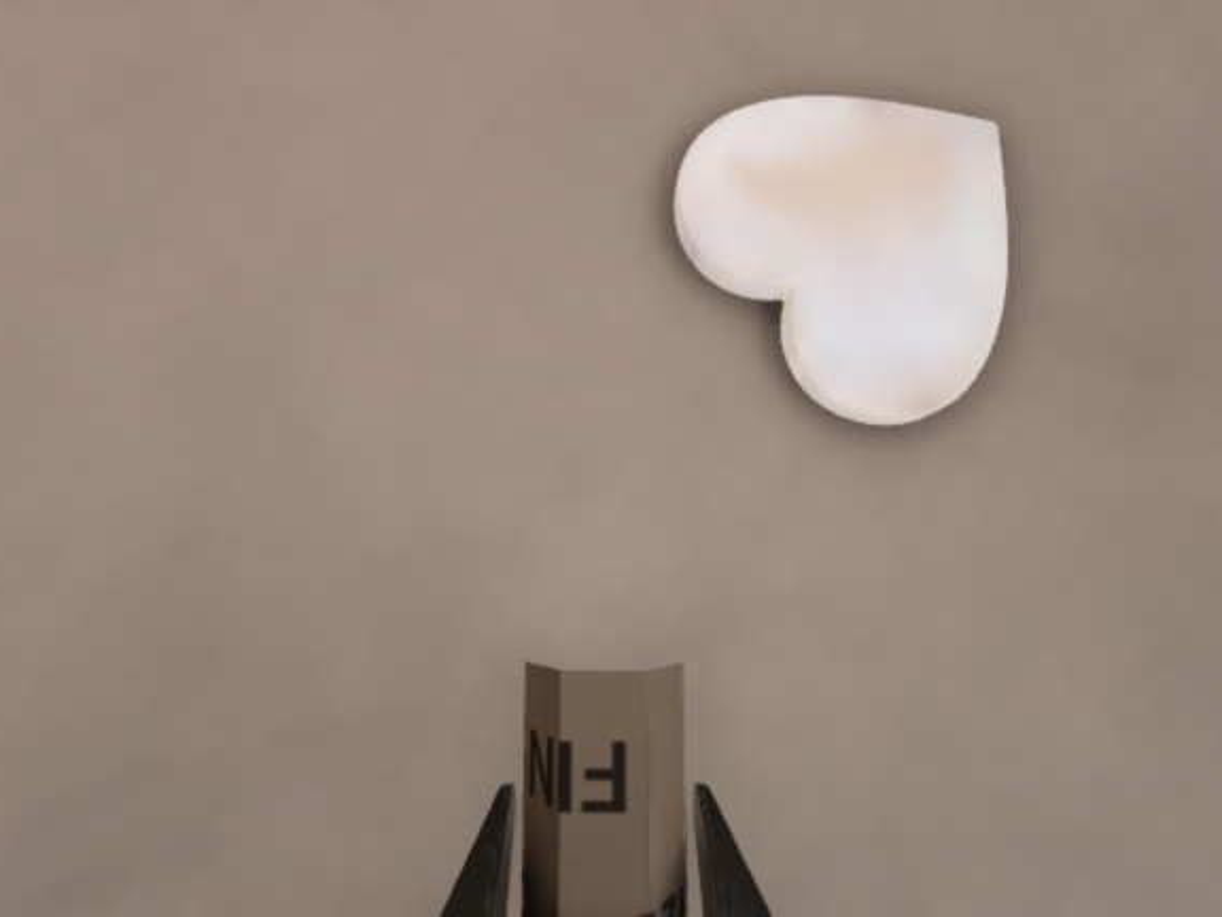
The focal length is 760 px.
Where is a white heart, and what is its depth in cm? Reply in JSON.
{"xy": [894, 196], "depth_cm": 18.7}
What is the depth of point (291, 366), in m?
0.190
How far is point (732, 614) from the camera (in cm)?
18.1
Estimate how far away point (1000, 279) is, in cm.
18.4
